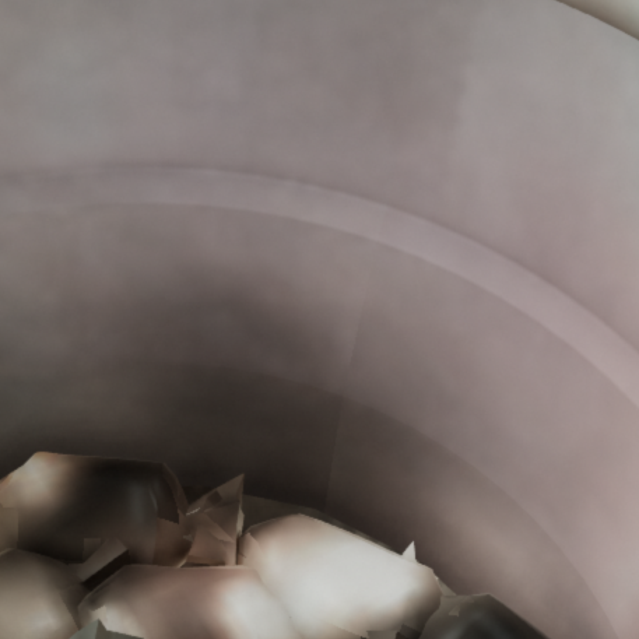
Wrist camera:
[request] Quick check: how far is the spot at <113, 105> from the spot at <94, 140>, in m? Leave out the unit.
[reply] 0.003
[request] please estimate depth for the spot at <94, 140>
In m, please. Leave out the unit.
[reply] 0.096
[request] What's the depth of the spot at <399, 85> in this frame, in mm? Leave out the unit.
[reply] 91
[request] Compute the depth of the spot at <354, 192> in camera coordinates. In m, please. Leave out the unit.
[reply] 0.097
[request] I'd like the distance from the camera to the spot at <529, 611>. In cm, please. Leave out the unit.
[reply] 10.5
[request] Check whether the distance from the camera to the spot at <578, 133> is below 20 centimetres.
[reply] yes
